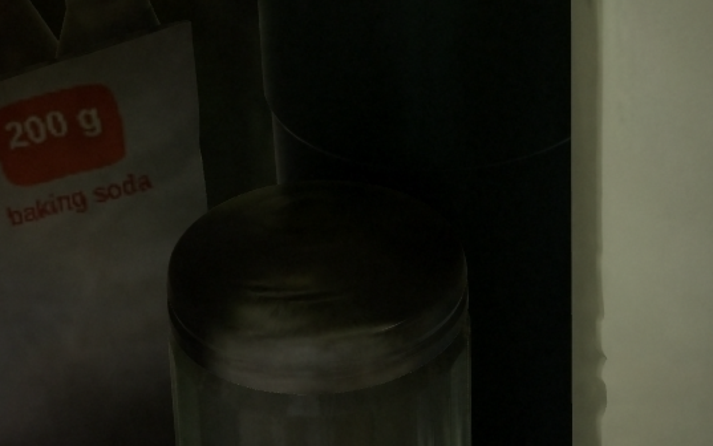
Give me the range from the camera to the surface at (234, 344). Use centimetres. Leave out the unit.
59.5
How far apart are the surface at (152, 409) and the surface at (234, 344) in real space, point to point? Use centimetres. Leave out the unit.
15.6
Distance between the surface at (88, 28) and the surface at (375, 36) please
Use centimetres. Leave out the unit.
12.1
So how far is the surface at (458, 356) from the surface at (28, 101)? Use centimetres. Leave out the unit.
14.4
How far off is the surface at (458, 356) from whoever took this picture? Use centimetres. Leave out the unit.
61.5
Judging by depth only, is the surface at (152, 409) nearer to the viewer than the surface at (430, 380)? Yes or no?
No
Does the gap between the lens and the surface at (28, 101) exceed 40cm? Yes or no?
Yes
